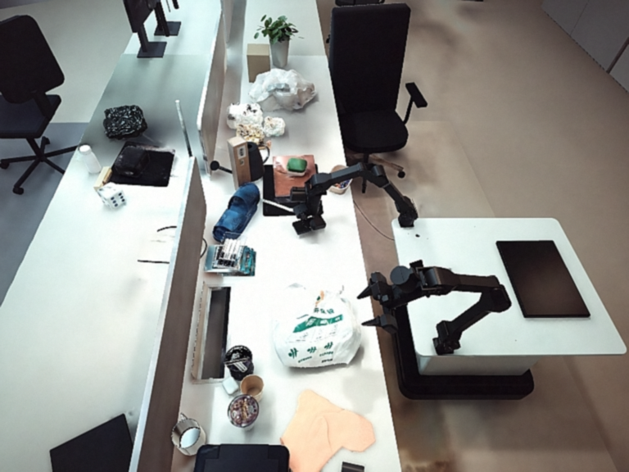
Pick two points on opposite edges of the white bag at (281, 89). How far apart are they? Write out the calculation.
True size ≈ 41.5 cm
Endpoints: (248, 92), (314, 87)
Size in the image = sqrt((314 - 248)^2 + (92 - 87)^2) = 66 px
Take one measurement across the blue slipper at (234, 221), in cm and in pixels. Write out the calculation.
True size ≈ 11.7 cm
Endpoints: (222, 213), (244, 228)
Size in the image = sqrt((244 - 222)^2 + (228 - 213)^2) = 27 px
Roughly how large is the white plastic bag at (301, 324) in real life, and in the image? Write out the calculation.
True size ≈ 30.2 cm
Endpoints: (272, 328), (356, 319)
Size in the image = sqrt((356 - 272)^2 + (328 - 319)^2) = 84 px
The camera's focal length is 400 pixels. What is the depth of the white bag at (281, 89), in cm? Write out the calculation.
Distance = focal length * true size / size in the image = 400 * 41.5 / 66 = 251.5 cm
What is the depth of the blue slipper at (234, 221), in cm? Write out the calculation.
Distance = focal length * true size / size in the image = 400 * 11.7 / 27 = 173.3 cm
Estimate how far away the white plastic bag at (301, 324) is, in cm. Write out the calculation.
Distance = focal length * true size / size in the image = 400 * 30.2 / 84 = 143.8 cm
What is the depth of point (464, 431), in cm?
201.5
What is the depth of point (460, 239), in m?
1.83
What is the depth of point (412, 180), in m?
3.18
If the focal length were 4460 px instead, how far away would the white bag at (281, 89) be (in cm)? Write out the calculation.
Distance = focal length * true size / size in the image = 4460 * 41.5 / 66 = 2804.4 cm
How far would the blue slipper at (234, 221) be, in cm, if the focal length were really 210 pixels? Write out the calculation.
Distance = focal length * true size / size in the image = 210 * 11.7 / 27 = 91.0 cm
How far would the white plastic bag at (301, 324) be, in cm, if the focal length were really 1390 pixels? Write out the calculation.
Distance = focal length * true size / size in the image = 1390 * 30.2 / 84 = 499.7 cm
